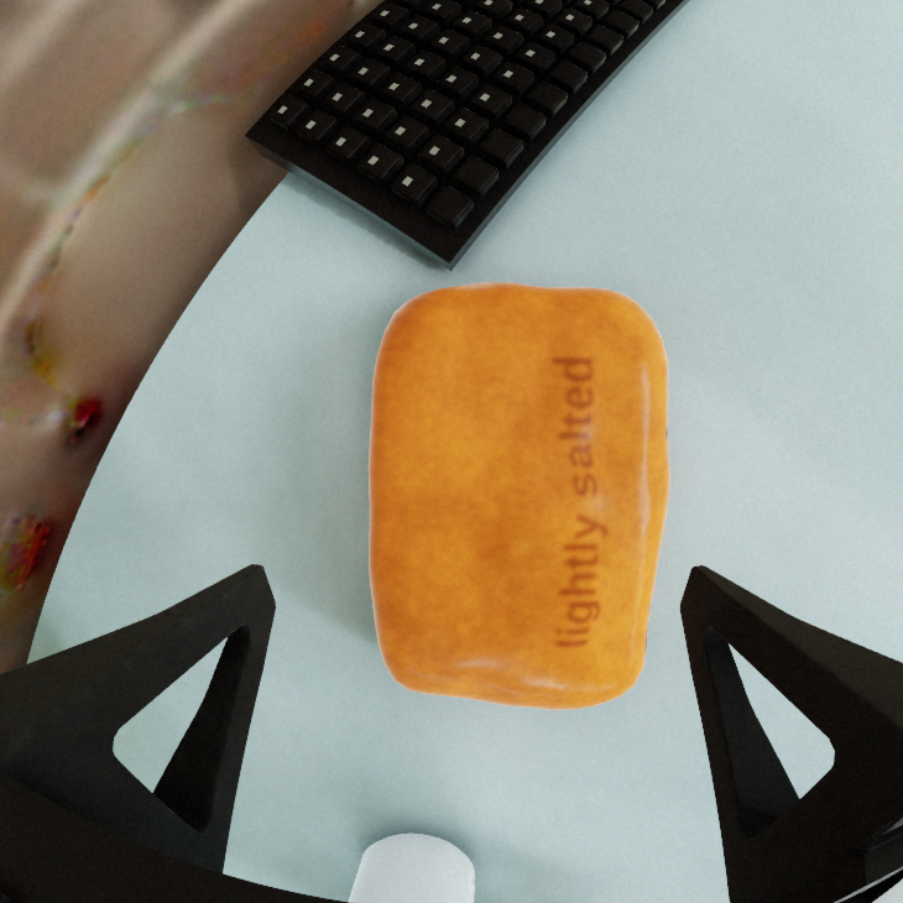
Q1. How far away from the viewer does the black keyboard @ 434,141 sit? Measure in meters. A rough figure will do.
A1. ~0.19 meters.

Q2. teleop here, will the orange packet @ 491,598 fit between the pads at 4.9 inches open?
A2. Yes.

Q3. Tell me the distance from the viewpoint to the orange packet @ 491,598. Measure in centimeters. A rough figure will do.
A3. ~14 centimeters.

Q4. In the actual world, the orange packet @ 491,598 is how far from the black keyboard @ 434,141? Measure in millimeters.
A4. ~185 millimeters.

